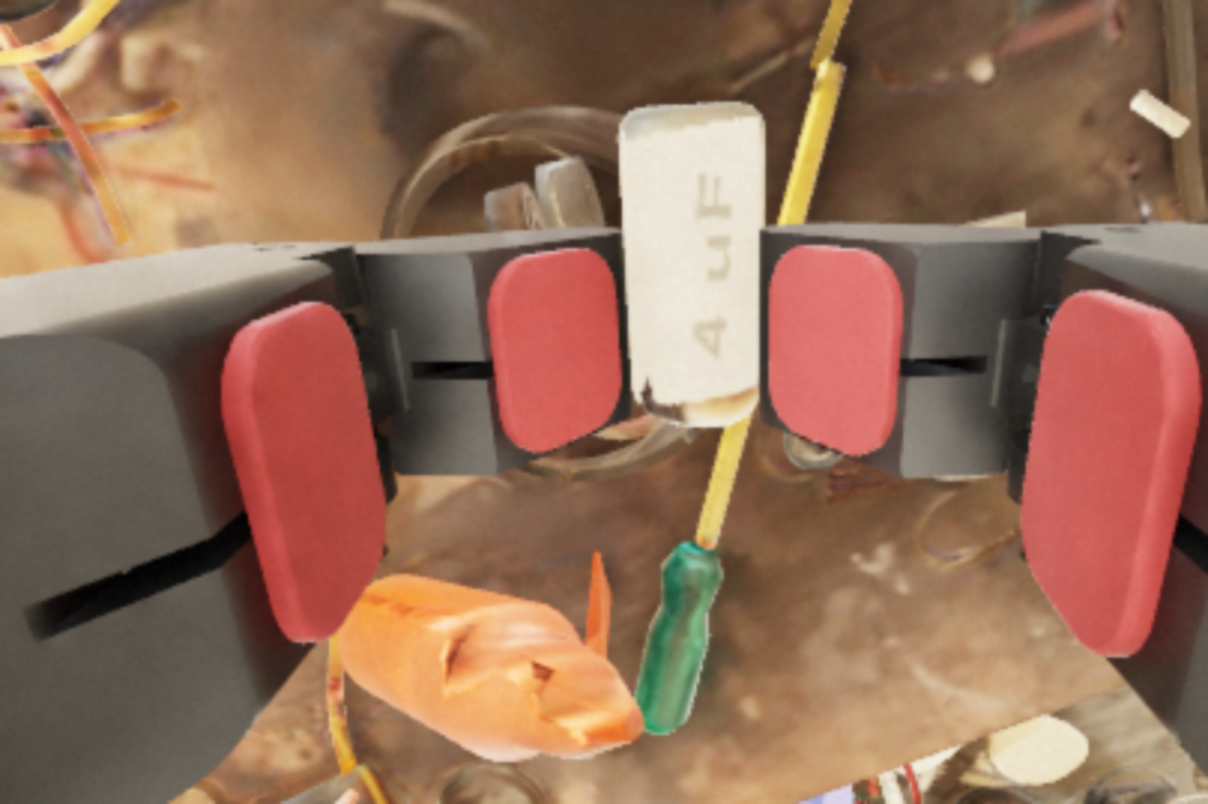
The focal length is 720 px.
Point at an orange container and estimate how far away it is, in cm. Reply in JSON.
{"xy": [497, 650], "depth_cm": 21.0}
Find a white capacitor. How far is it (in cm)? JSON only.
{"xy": [707, 279], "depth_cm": 13.6}
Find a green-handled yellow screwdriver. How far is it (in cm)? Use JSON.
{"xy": [695, 575], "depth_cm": 26.6}
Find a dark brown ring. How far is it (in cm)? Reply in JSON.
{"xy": [569, 124], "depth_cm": 20.8}
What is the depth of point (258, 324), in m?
0.068
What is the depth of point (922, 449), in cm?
11.8
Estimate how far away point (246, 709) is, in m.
0.067
